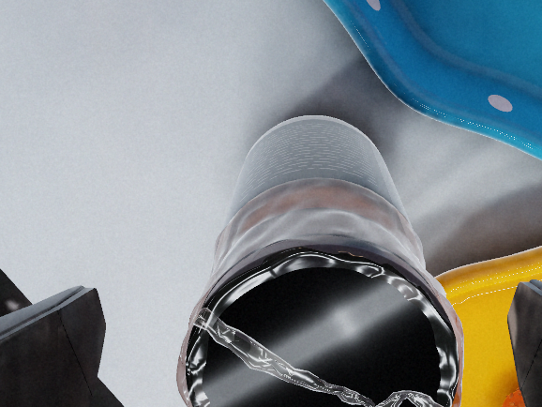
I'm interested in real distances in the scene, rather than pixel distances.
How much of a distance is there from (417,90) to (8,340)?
11.2 cm

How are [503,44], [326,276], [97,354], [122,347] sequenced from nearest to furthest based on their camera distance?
[326,276], [97,354], [503,44], [122,347]

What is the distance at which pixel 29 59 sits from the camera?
7.79 inches

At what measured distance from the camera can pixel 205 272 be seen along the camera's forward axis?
21.4 centimetres

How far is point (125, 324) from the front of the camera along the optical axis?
22.1cm

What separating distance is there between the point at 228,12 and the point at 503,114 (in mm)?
76

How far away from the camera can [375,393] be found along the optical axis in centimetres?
10.9

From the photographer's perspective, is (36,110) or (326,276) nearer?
(326,276)

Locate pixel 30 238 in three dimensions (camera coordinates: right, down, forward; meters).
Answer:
(-0.070, 0.010, 0.214)

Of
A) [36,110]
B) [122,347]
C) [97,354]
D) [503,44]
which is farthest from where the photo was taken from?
[122,347]

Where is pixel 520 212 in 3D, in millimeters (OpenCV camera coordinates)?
(72, 3, 205)

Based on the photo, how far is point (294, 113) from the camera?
0.653 feet

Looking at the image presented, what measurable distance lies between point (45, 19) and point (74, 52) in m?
0.011

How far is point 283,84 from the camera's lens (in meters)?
0.197

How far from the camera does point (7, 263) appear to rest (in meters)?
0.216

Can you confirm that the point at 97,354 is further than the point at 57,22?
No

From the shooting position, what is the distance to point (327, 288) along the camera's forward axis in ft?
0.340

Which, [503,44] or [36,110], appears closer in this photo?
[503,44]

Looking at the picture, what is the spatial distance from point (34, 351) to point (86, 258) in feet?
0.382

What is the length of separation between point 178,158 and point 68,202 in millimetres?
34

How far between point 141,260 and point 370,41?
9.5 cm

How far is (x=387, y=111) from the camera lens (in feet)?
0.648

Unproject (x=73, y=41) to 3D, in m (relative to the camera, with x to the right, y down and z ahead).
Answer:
(-0.053, -0.043, 0.196)
